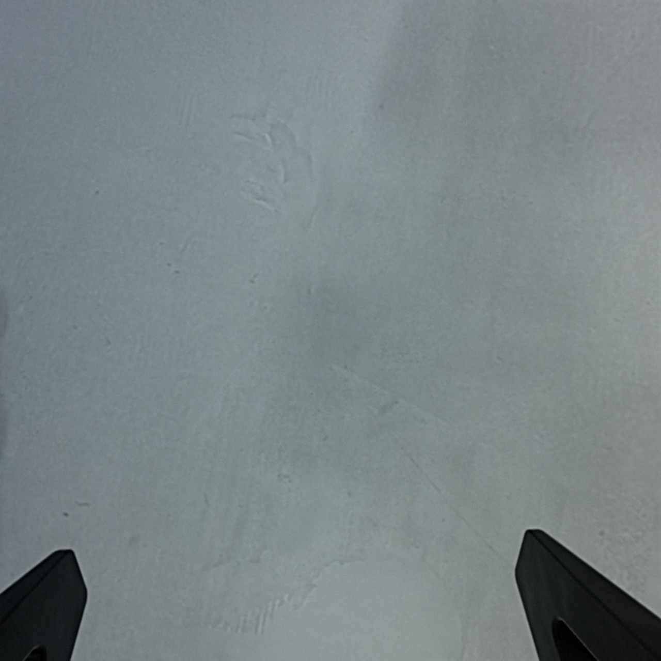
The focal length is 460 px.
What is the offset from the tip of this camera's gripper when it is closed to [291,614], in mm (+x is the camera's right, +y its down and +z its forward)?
(-12, 76, 106)

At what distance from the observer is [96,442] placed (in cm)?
22.4

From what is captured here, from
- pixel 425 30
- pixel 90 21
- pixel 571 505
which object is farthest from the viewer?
pixel 90 21

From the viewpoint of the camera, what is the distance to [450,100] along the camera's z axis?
226 mm

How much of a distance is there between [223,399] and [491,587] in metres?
0.140

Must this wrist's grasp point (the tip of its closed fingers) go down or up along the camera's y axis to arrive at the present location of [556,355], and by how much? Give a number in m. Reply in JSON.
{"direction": "up", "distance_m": 0.035}

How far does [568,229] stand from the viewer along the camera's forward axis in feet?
0.679

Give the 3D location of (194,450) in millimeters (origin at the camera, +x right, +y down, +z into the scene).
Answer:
(-64, 56, 216)

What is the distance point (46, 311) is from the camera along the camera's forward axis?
240mm

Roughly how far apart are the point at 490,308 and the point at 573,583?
0.475 ft

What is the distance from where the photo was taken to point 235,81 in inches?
9.67

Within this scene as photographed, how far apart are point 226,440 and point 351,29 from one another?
218mm

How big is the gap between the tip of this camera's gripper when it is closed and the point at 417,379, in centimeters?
12.5

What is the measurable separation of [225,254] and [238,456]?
0.098 m

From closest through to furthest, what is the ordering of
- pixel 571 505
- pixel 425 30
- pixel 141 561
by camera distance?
1. pixel 571 505
2. pixel 141 561
3. pixel 425 30

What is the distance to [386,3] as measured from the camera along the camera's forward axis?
240mm

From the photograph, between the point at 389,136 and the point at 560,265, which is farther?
the point at 389,136

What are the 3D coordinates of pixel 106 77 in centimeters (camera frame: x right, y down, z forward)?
(-12.6, -14.2, 25.9)

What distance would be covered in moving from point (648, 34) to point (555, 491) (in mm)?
215

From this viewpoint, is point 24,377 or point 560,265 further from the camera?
point 24,377

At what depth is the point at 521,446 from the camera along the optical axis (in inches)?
7.68

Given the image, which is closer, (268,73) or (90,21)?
(268,73)

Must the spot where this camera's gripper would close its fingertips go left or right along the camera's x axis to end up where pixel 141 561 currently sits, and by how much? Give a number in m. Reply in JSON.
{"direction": "left", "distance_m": 0.082}

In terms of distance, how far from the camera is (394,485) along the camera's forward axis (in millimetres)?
200

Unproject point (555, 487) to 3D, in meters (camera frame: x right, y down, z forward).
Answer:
(0.093, 0.065, 0.190)

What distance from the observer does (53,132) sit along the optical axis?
258 millimetres

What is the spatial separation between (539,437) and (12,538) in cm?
25.0
